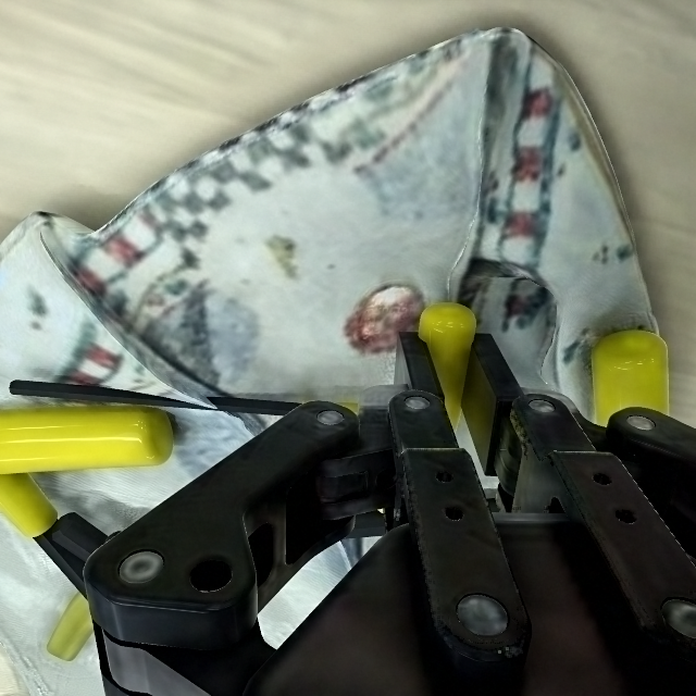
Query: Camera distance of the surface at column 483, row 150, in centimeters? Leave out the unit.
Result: 13.3
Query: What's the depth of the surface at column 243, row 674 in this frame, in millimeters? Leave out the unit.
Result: 80
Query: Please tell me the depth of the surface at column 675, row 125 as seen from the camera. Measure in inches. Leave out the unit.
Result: 5.9
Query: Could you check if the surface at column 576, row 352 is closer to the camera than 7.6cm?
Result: No
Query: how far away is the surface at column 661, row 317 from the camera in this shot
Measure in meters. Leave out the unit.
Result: 0.177
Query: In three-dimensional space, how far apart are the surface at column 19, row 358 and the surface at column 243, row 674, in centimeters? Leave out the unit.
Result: 12.4
